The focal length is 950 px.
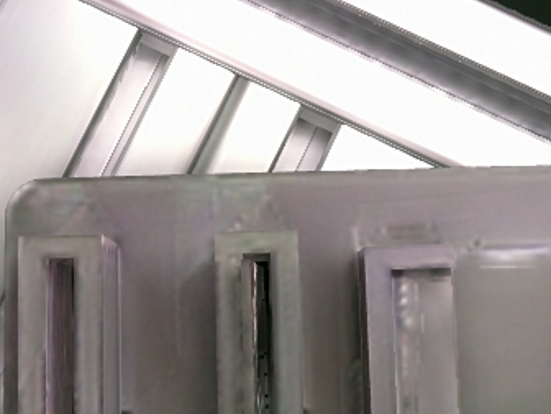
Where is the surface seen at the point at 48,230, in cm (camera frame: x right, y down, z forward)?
(-4.7, 0.5, 19.7)

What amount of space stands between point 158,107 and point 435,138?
0.061m

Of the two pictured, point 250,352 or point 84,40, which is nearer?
point 250,352

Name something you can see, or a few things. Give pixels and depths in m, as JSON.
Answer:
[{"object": "ram stick", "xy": [255, 360], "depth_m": 0.171}]

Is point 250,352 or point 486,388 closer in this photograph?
point 250,352

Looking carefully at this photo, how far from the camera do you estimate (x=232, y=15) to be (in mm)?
211

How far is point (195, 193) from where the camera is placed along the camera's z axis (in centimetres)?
19.9

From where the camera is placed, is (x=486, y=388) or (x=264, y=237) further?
(x=486, y=388)

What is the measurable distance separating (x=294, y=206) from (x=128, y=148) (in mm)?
39

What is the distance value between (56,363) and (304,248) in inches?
2.17

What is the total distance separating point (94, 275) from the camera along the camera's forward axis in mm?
172

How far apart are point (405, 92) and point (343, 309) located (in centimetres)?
5.0

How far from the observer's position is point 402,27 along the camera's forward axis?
0.693ft

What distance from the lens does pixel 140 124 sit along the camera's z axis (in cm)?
20.8

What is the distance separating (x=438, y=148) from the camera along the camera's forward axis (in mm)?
208

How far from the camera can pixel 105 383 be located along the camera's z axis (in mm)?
173

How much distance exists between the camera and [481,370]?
19.5 cm

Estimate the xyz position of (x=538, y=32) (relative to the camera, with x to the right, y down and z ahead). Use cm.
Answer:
(5.8, -3.8, 21.1)
